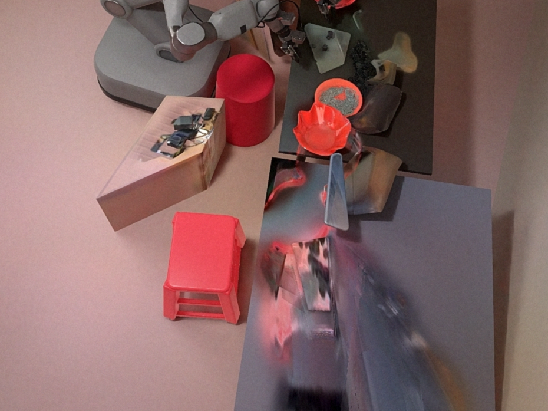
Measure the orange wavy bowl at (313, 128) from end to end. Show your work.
Actual size ≈ 20.9 cm
Edge pixels: (298, 119), (346, 139)
Apparent size = √((346 − 298)² + (139 − 119)²) = 52 px
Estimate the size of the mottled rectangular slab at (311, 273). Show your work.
Actual size ≈ 26.5 cm
Edge pixels: (309, 240), (315, 311)
Apparent size = √((315 − 309)² + (311 − 240)²) = 71 px
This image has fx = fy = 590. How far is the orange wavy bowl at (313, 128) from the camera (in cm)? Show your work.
Depth = focal length × actual size / apparent size = 590 × 20.9 / 52 = 237.1 cm
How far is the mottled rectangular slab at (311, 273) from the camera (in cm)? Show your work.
Depth = focal length × actual size / apparent size = 590 × 26.5 / 71 = 220.2 cm
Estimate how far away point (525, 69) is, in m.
3.254
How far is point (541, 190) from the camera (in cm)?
240.3
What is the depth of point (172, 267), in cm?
233.2
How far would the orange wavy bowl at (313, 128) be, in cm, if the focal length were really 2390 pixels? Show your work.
Depth = focal length × actual size / apparent size = 2390 × 20.9 / 52 = 960.6 cm
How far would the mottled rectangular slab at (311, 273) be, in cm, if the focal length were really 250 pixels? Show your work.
Depth = focal length × actual size / apparent size = 250 × 26.5 / 71 = 93.3 cm
